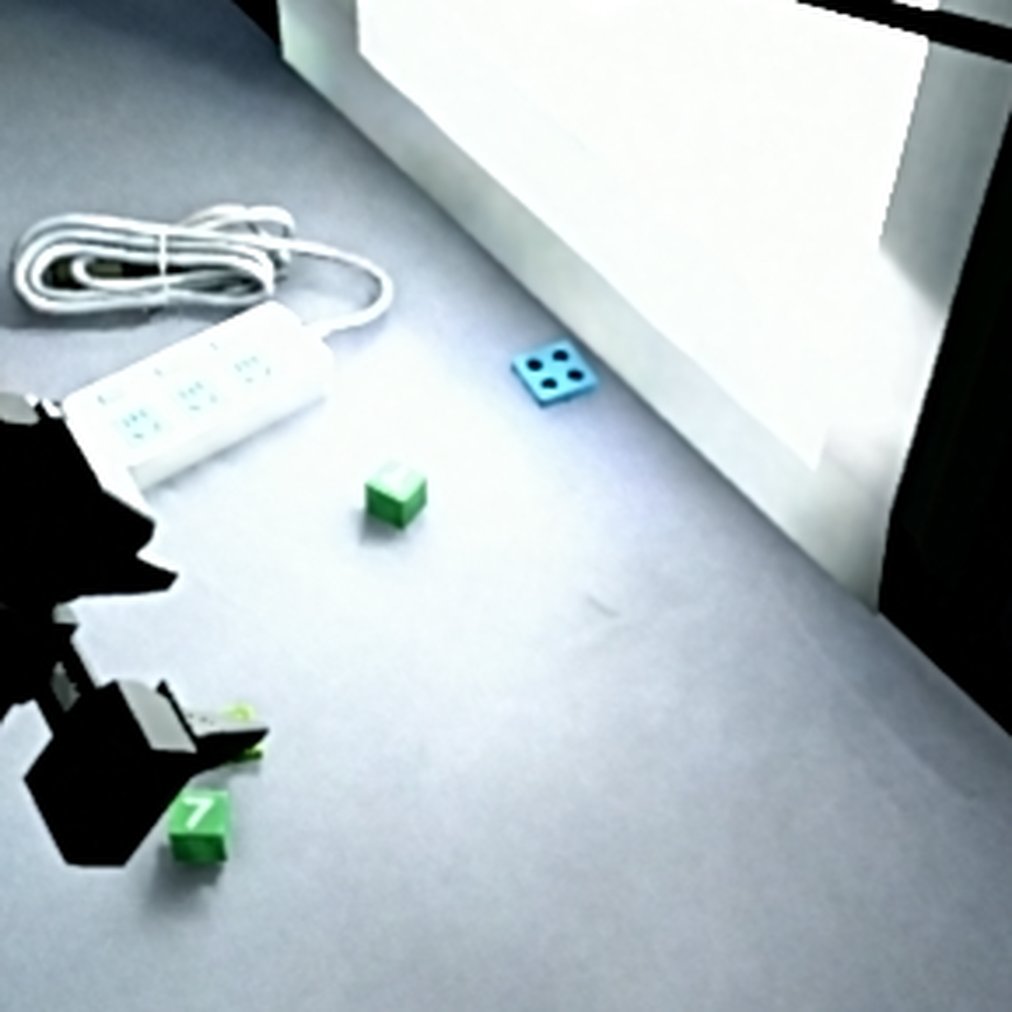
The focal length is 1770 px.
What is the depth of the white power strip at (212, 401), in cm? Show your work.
True size ~ 7.6 cm
Opposite edges: (185, 343), (233, 444)
Size in pixels = sqrt((233 - 185)**2 + (444 - 343)**2) = 112 px
Distance from the camera = focal length * true size / size in pixels = 1770 * 7.6 / 112 = 120.1 cm
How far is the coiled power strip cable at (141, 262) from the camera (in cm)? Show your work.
True size ~ 18.5 cm
Opposite edges: (7, 269), (290, 255)
Size in pixels = sqrt((290 - 7)**2 + (269 - 255)**2) = 283 px
Distance from the camera = focal length * true size / size in pixels = 1770 * 18.5 / 283 = 115.7 cm
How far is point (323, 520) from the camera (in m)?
1.135
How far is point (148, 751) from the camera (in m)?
0.604
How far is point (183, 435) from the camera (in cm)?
112.0
